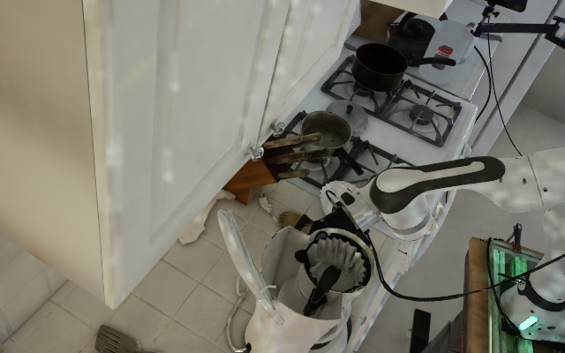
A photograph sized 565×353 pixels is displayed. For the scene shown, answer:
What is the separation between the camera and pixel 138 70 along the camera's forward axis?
1.569ft

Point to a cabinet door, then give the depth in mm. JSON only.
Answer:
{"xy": [164, 127], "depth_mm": 594}

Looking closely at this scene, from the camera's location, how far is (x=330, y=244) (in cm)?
110.0

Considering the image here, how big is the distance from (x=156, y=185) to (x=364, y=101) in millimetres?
1391

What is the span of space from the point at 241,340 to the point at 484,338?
769 mm

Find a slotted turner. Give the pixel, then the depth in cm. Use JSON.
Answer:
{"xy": [124, 348], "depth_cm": 115.5}

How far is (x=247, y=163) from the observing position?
4.490ft

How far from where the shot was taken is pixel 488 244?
5.901ft

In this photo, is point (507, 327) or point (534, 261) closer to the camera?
point (507, 327)

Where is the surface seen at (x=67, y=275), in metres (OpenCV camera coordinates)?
(-0.294, 0.136, 0.743)

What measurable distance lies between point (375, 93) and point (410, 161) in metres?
0.369

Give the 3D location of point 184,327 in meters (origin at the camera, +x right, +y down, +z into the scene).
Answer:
(-0.221, 0.340, 1.221)

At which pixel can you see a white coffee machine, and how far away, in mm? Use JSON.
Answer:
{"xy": [271, 330], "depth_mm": 1071}

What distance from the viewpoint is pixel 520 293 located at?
1525 millimetres

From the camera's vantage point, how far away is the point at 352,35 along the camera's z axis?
2136mm

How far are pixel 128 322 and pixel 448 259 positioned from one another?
1.865 m

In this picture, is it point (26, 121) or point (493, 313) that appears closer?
point (26, 121)

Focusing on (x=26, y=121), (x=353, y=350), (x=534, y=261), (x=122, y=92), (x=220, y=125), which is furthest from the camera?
(x=353, y=350)

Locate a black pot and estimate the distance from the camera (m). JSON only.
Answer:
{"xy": [375, 76], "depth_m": 1.851}

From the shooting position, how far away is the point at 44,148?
559mm

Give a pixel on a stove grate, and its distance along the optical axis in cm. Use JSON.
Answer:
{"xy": [389, 108], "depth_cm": 188.5}

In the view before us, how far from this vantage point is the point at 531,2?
7.866 feet
